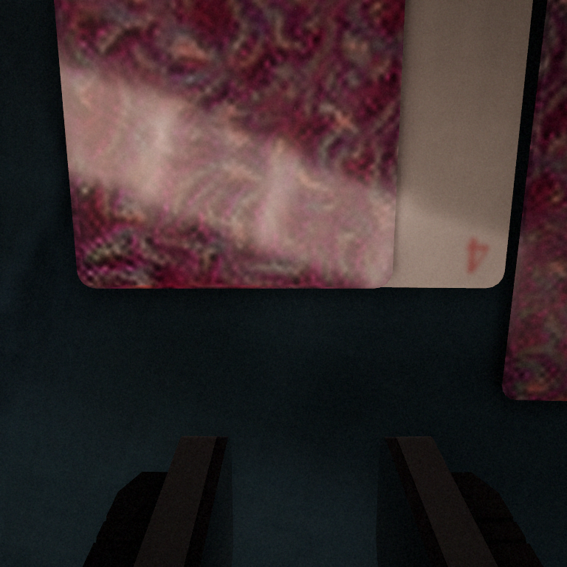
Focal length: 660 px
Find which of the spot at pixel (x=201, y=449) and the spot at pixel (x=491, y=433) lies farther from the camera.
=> The spot at pixel (x=491, y=433), it's more distant.
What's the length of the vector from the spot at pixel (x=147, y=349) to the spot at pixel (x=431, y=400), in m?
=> I'd say 0.056 metres.
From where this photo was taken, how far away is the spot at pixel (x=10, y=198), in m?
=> Looks like 0.119 metres.
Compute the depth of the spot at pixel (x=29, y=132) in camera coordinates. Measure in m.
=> 0.116 metres or so.
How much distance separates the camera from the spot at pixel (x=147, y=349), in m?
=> Roughly 0.126 metres from the viewpoint.
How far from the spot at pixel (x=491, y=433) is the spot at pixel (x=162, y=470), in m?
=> Somewhere around 0.067 metres.
